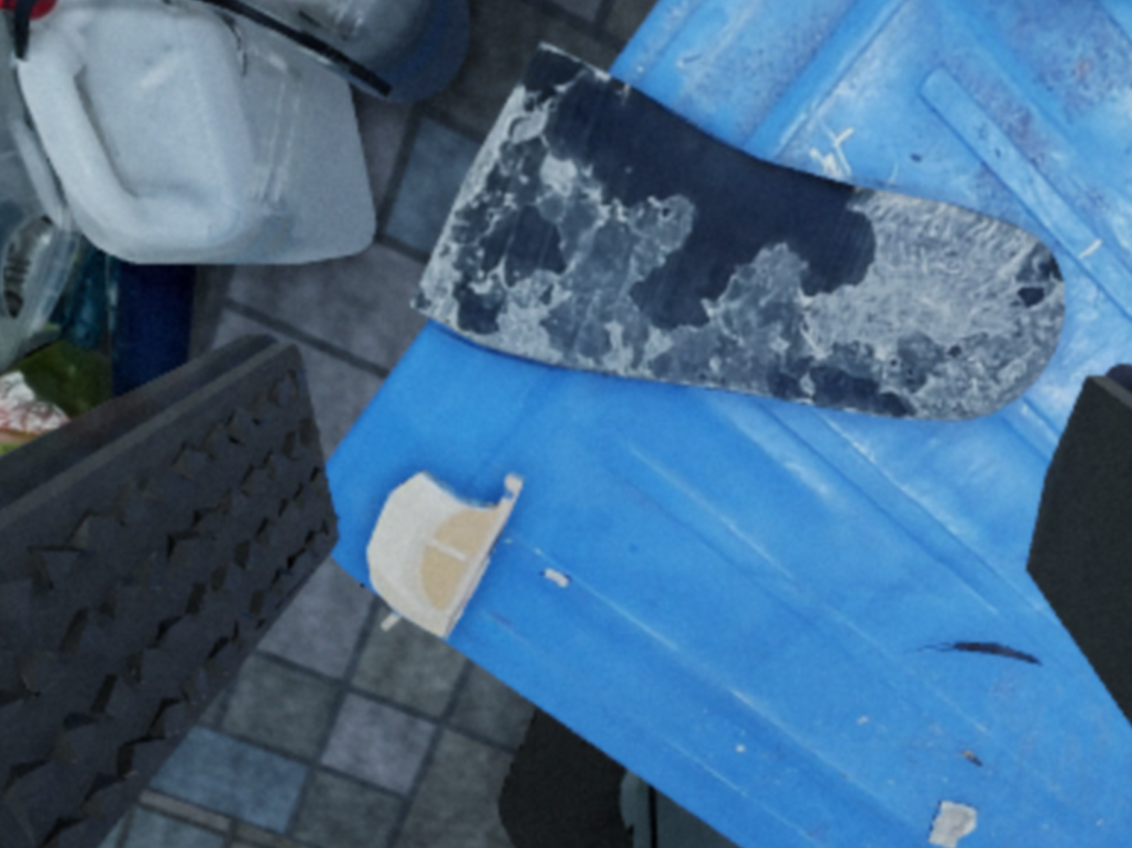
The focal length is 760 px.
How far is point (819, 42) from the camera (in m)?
0.24
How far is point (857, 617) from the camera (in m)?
0.30
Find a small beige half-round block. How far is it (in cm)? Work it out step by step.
Location: (406, 553)
Edge pixels: (378, 519), (486, 566)
Size in pixels = sqrt((486 - 378)^2 + (566 - 519)^2) = 118 px
True size ≈ 4.3 cm
Depth = focal length * true size / size in pixels = 760 * 4.3 / 118 = 27.7 cm
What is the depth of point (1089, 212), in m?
0.26
